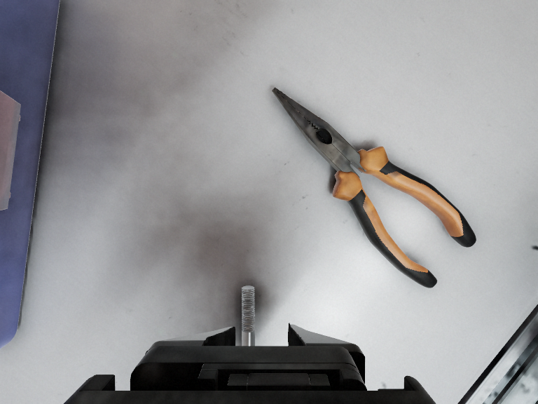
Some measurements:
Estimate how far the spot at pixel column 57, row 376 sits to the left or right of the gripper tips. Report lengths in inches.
5.4 in left.
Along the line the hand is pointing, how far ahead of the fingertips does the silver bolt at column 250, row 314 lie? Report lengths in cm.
~1.9 cm.
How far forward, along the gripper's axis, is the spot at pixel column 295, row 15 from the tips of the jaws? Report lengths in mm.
~30 mm.
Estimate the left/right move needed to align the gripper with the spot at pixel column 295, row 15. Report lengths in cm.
2.3 cm right.
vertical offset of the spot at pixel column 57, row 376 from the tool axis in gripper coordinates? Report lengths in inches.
1.4 in down.
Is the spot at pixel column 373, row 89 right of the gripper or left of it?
Right.
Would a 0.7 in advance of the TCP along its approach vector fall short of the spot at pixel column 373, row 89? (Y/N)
Y.
